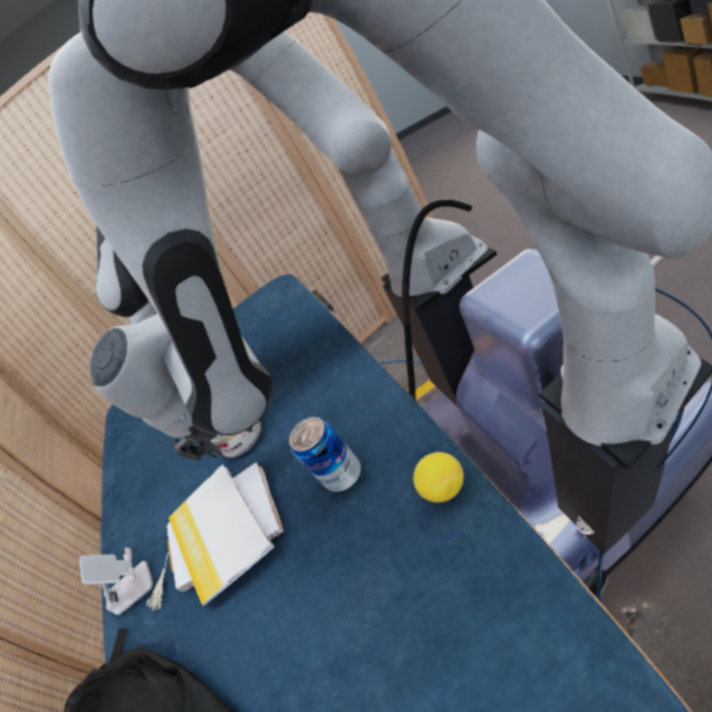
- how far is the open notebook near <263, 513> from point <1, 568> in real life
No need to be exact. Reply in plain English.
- The open notebook near <263, 513> lies at a distance from point <1, 568> of about 88 cm.
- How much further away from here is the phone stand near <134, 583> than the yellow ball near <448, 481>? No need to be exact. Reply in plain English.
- The front-to-back separation from the yellow ball near <448, 481> back to the phone stand near <134, 583> is 14 cm.
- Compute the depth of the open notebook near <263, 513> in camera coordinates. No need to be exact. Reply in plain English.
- The open notebook near <263, 513> sits 64 cm from the camera.
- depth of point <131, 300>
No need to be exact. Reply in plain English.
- From the viewpoint of this photo, point <131, 300> is 65 cm away.
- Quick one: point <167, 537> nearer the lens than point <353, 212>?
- Yes.
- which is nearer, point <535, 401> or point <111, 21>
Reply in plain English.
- Measured from the camera, the closer of point <535, 401> and point <111, 21> is point <111, 21>.
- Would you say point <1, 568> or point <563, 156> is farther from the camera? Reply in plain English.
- Seen from the camera, of point <1, 568> and point <563, 156> the further one is point <1, 568>.
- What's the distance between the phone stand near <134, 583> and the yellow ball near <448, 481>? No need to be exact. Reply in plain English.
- A string stretched from the phone stand near <134, 583> to the yellow ball near <448, 481> would measure 58 cm.
